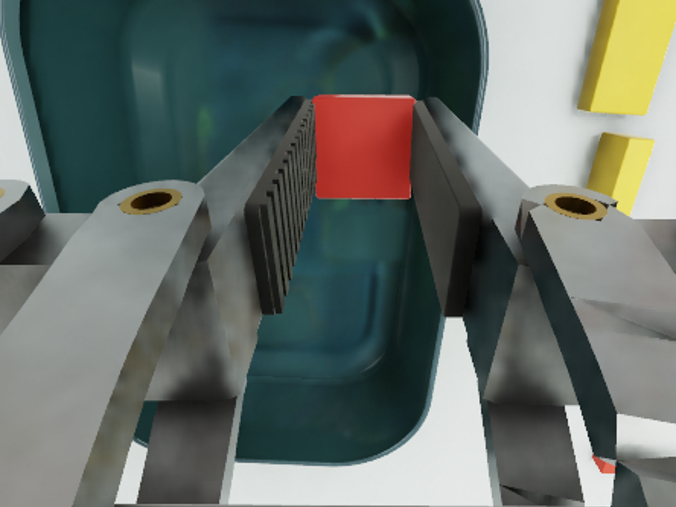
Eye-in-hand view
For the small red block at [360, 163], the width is 2.6 cm.
